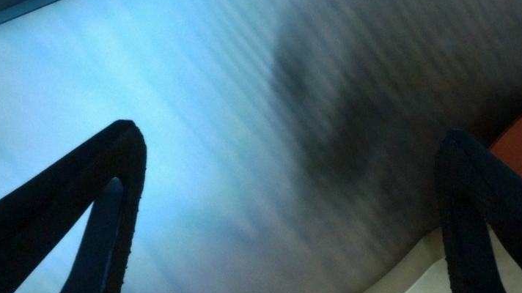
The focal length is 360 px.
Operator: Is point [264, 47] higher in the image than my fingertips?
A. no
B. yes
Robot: B
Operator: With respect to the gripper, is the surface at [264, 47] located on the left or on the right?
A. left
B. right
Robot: A
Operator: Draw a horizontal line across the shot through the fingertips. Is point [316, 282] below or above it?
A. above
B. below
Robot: B
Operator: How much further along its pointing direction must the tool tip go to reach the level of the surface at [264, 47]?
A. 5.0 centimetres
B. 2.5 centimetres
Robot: A
